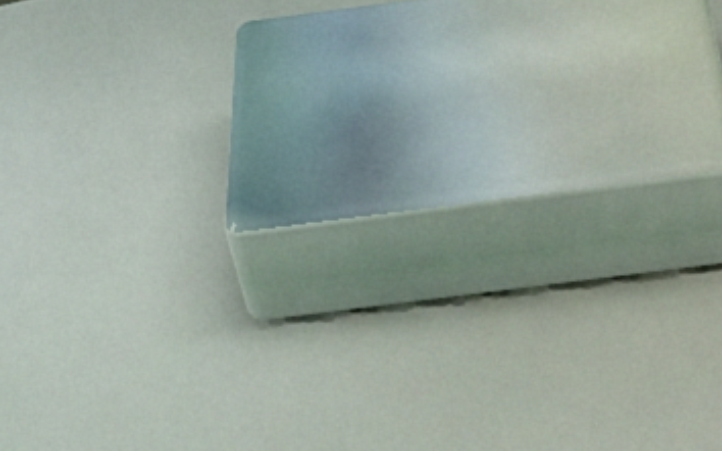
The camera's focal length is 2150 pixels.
The spot at <186, 13> is how far from the flat white box @ <439, 194>, in centimetres? Digits only. 15.0
Assess if the spot at <98, 174> is at a larger distance from the camera than the flat white box @ <439, 194>. True or false? true
Measure the spot at <58, 411> to the spot at <290, 398>, straight line. (Unit: centimetres) Digits only. 5.7
Tell me the distance from the viewpoint to the spot at <290, 398>. (Unit: centimetres) Digits only. 51.5
Need to know if the spot at <58, 411> is further from the camera than the spot at <186, 13>. True or false? false
Please identify which of the spot at <394, 349> and the spot at <72, 78> is nearest the camera. spot at <394, 349>
Tell me the distance between the camera and the spot at <258, 137>. (Unit: centimetres) Digits only. 53.2
